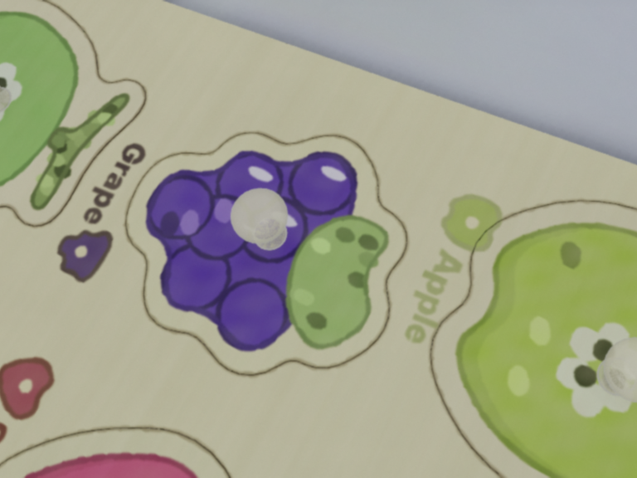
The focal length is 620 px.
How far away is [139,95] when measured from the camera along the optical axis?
5.72 inches

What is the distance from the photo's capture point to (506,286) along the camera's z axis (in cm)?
12.2

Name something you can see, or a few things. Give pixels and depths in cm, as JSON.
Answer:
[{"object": "fruit puzzle board", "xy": [36, 374], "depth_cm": 12.7}]

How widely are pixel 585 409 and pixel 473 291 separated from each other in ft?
0.097

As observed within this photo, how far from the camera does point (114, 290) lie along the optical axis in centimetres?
13.1

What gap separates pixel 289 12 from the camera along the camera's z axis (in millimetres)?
156

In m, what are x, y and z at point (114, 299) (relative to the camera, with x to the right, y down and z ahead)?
(-0.042, 0.013, 0.131)

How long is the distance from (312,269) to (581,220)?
0.056 m

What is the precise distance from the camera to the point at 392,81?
139mm

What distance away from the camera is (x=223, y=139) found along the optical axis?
5.49 inches

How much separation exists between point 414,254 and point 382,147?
25 millimetres

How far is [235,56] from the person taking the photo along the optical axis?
14.6cm

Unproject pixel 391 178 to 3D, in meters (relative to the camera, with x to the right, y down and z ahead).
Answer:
(0.015, -0.013, 0.132)

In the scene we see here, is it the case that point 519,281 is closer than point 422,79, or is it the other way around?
point 519,281

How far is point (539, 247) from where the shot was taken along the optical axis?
123mm

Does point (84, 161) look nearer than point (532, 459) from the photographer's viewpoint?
No

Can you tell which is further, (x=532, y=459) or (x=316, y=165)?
(x=316, y=165)

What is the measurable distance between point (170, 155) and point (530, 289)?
0.268 feet
